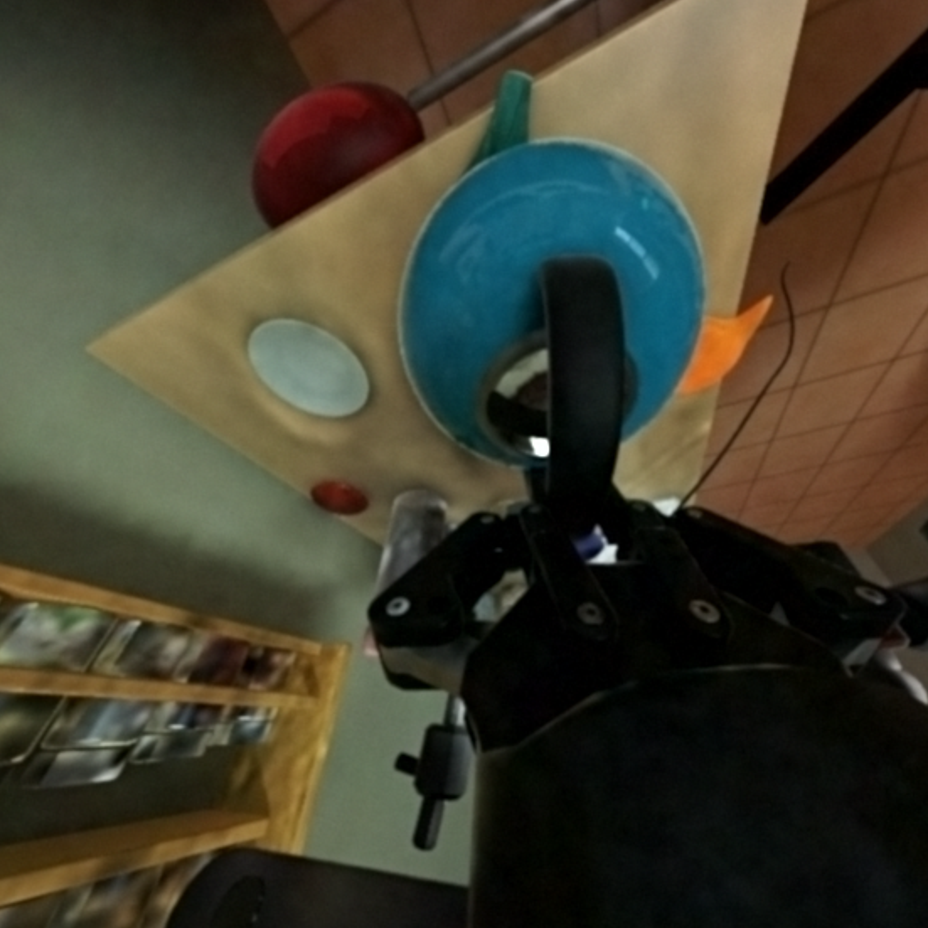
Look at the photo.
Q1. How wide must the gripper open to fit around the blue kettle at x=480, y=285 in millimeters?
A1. 169

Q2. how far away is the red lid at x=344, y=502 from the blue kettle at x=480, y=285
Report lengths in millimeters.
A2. 384

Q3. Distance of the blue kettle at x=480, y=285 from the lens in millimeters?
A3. 151

